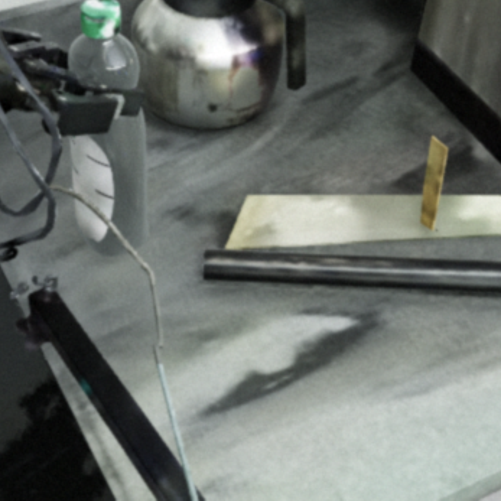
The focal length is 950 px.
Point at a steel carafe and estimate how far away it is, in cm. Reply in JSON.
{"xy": [227, 68], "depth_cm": 100.1}
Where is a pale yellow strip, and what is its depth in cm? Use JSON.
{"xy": [305, 223], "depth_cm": 94.0}
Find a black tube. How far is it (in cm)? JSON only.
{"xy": [480, 272], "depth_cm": 86.4}
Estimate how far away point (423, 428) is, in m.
0.773
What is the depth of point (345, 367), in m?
0.819
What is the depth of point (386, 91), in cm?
112.0
